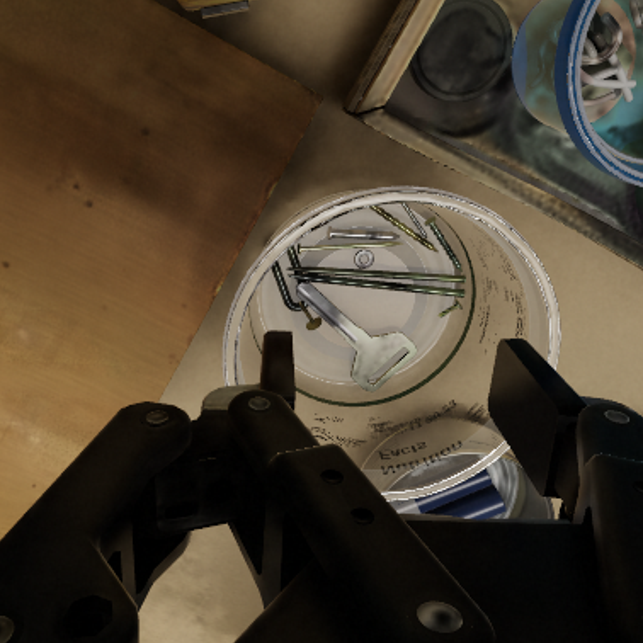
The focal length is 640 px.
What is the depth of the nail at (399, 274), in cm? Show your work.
Actual size ≈ 7.8 cm
Edge pixels: (287, 268), (465, 279)
Size in pixels = √((465 - 287)² + (279 - 268)²) = 178 px
Depth = focal length · actual size / size in pixels = 640 · 7.8 / 178 = 28.0 cm
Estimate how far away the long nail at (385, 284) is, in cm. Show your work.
Actual size ≈ 7.9 cm
Edge pixels: (287, 275), (465, 293)
Size in pixels = √((465 - 287)² + (293 - 275)²) = 179 px
Depth = focal length · actual size / size in pixels = 640 · 7.9 / 179 = 28.2 cm
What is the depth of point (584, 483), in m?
0.104
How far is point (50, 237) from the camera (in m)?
0.245
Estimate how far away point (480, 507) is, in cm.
30.4
